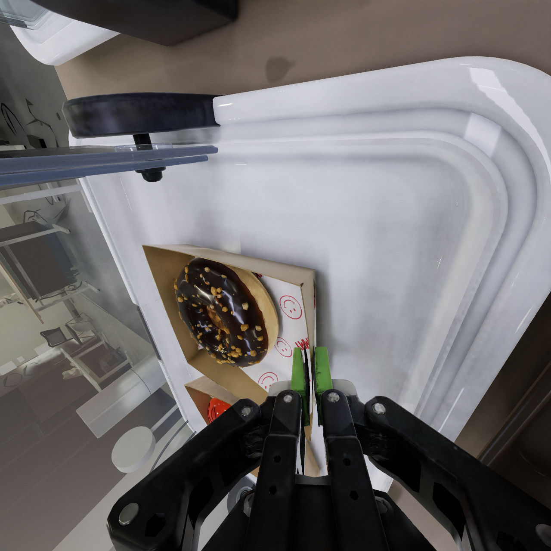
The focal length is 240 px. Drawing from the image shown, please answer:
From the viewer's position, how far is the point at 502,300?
0.257ft

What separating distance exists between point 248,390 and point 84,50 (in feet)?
0.854

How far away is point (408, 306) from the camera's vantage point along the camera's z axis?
0.406ft

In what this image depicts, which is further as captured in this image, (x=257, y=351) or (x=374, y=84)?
(x=257, y=351)

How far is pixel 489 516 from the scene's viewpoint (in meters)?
0.064

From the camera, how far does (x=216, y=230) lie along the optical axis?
182mm

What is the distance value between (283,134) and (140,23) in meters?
0.090

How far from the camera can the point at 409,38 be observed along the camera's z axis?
8.5cm

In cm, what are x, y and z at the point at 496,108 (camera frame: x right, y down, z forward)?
(5.5, -4.2, 6.0)

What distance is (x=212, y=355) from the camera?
0.195m

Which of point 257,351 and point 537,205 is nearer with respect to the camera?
point 537,205

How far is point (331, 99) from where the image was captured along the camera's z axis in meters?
0.080

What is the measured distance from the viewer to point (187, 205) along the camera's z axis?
0.188 metres

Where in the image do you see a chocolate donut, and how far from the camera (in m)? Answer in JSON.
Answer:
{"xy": [239, 319], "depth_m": 0.156}

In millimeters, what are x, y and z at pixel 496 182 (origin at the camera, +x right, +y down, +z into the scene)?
(61, -26, 67)

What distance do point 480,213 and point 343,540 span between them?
102 millimetres

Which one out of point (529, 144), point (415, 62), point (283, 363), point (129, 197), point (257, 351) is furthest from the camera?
point (129, 197)

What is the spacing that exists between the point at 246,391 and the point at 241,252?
124mm
